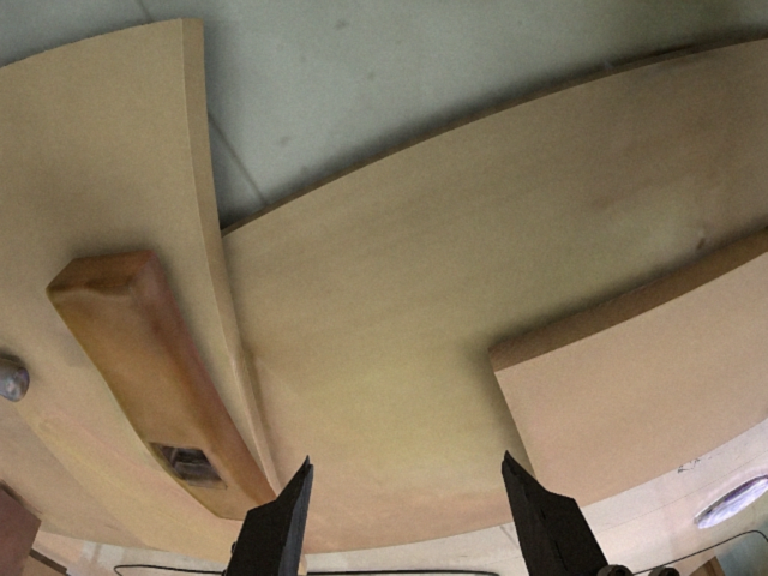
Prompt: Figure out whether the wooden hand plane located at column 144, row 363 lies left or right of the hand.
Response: left

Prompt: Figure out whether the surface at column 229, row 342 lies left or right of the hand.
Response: left

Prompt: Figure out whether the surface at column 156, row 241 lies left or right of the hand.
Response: left

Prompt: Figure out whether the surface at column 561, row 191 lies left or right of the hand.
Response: right

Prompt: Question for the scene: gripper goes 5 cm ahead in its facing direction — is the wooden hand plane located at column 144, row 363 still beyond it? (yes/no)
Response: no

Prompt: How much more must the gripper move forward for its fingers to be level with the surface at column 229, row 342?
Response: 64 mm

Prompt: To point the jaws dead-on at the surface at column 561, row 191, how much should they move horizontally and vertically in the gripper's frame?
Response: 68 mm right; 90 mm up

